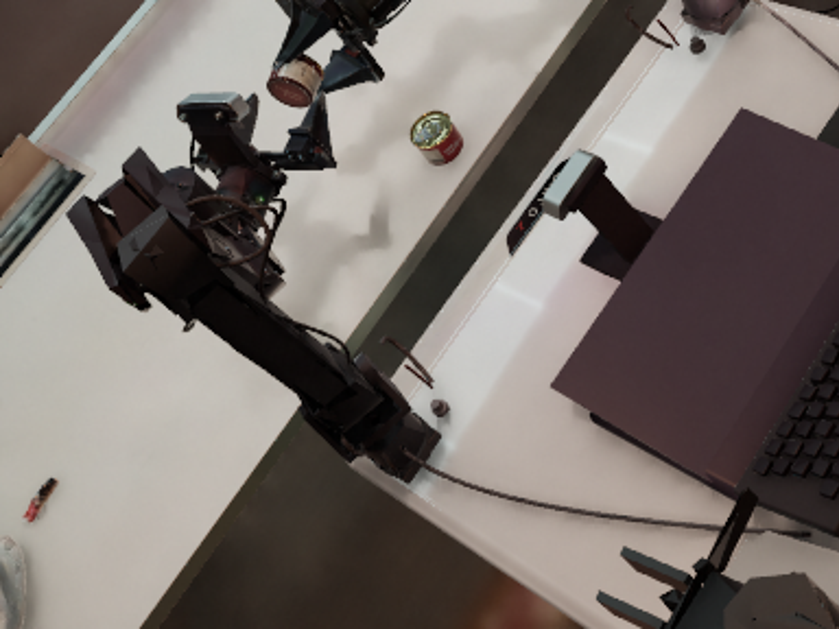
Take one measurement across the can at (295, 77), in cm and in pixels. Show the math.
True size ≈ 6.1 cm
Opposite edges: (284, 104), (305, 54)
Apparent size = √((305 - 284)² + (104 - 54)²) = 54 px
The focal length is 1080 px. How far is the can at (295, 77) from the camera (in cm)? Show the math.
Depth = focal length × true size / apparent size = 1080 × 6.1 / 54 = 122.0 cm
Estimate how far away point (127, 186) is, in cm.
85.2
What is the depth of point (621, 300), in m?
1.055
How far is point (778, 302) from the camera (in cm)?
102.0
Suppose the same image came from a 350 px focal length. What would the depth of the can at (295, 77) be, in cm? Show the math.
Depth = focal length × true size / apparent size = 350 × 6.1 / 54 = 39.5 cm
